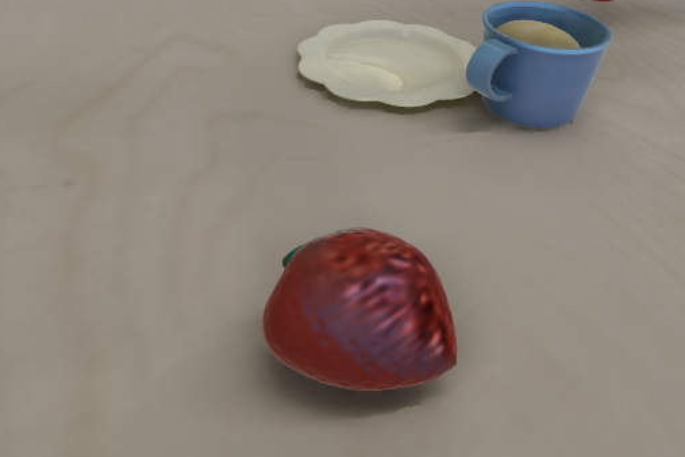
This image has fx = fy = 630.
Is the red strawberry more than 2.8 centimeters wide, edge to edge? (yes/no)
yes

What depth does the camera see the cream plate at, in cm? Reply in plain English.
The cream plate sits 32 centimeters from the camera.

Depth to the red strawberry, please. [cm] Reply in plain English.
The red strawberry sits 14 centimeters from the camera.

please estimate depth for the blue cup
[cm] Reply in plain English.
The range from the camera to the blue cup is 26 centimeters.

